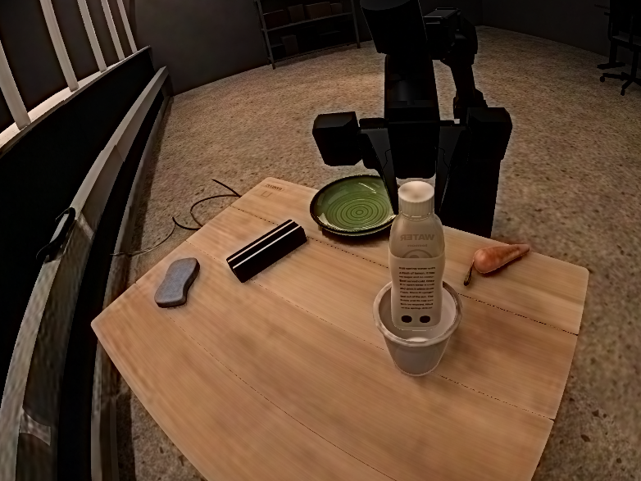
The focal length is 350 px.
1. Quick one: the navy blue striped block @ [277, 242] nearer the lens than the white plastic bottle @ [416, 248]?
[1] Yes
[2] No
2
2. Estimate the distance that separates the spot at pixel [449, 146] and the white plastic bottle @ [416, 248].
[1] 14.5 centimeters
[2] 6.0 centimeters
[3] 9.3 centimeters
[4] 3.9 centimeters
3
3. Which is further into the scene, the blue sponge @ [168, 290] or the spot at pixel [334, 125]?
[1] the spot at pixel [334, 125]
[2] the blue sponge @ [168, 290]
2
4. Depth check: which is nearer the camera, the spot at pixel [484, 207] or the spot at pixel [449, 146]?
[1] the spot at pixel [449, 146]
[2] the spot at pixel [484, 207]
1
